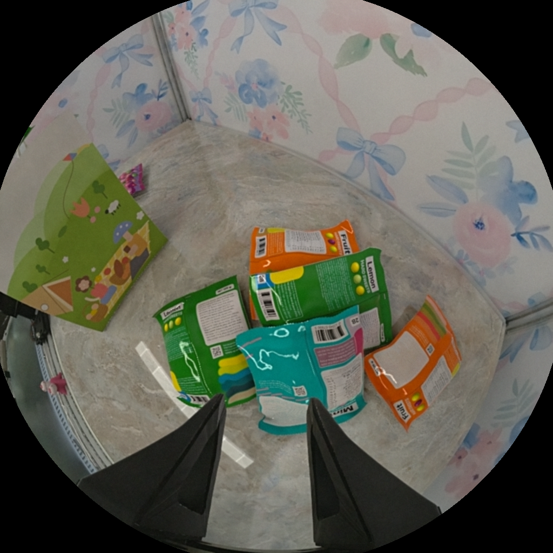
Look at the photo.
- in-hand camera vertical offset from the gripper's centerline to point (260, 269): Up 2.4 centimetres
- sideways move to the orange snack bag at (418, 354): Right 17.9 centimetres
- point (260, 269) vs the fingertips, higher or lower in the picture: Higher
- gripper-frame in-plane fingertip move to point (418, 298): Right 22.5 centimetres, then down 1.8 centimetres
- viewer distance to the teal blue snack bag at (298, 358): 17.4 centimetres
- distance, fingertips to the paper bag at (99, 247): 27.0 centimetres
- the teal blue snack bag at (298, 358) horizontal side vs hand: Right
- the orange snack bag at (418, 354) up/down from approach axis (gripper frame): Down 5.8 centimetres
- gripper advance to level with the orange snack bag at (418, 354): 9.4 centimetres
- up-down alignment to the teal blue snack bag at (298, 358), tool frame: Down 3.5 centimetres
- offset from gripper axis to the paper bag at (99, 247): Left 22.8 centimetres, then up 7.2 centimetres
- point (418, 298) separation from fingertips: 28.6 centimetres
